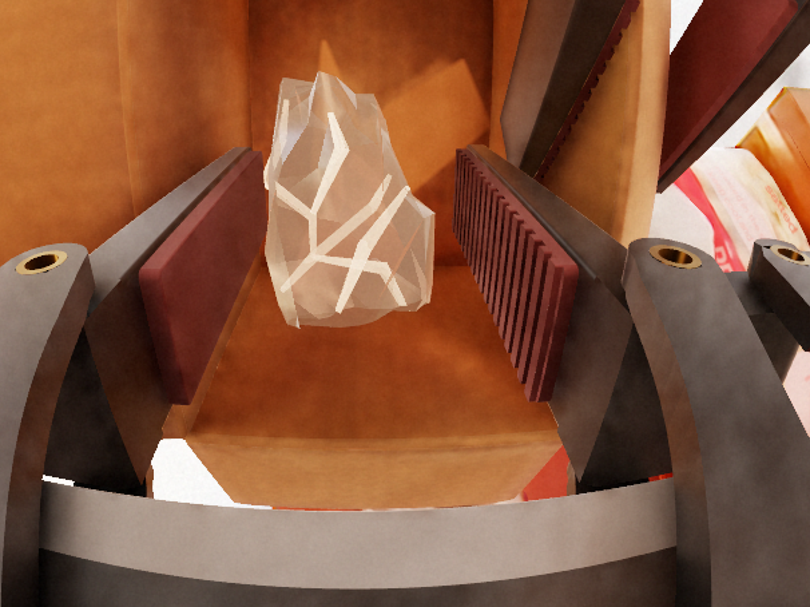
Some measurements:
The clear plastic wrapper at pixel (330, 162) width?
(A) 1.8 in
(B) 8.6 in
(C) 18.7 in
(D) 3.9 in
(A)
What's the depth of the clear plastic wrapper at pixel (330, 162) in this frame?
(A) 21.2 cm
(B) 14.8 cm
(B)
